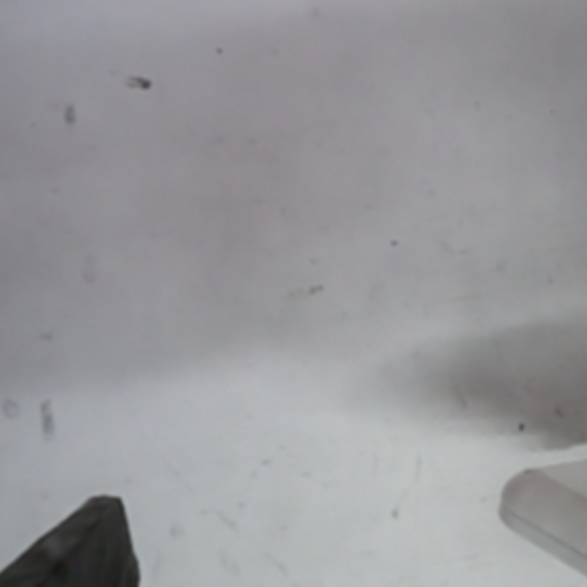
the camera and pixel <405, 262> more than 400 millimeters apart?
no
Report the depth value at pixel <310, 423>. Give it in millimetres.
234 millimeters
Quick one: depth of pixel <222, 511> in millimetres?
229 millimeters
